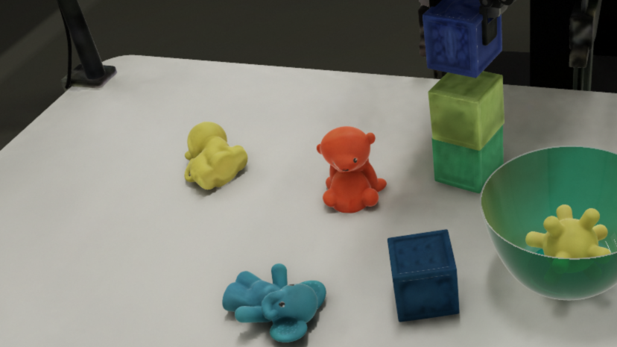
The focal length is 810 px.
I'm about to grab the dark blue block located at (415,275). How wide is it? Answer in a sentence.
The dark blue block located at (415,275) has a width of 5.4 cm.
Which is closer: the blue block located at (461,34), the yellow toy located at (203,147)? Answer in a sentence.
Between the blue block located at (461,34) and the yellow toy located at (203,147), the one more in the foreground is the blue block.
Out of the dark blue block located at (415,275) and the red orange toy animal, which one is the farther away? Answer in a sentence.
Given the dark blue block located at (415,275) and the red orange toy animal, the farther one from the lens is the red orange toy animal.
